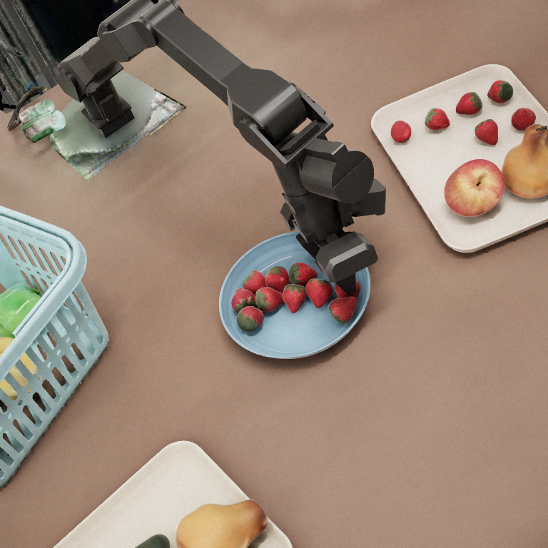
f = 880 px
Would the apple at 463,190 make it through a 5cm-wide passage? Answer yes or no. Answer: no
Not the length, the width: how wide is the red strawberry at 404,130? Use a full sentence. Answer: In reality, the red strawberry at 404,130 is 2.9cm wide.
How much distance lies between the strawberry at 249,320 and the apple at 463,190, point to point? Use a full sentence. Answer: The straight-line distance between the strawberry at 249,320 and the apple at 463,190 is 31.9cm.
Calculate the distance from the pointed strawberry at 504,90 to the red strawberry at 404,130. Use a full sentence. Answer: Between the pointed strawberry at 504,90 and the red strawberry at 404,130, the distance is 15.1cm.
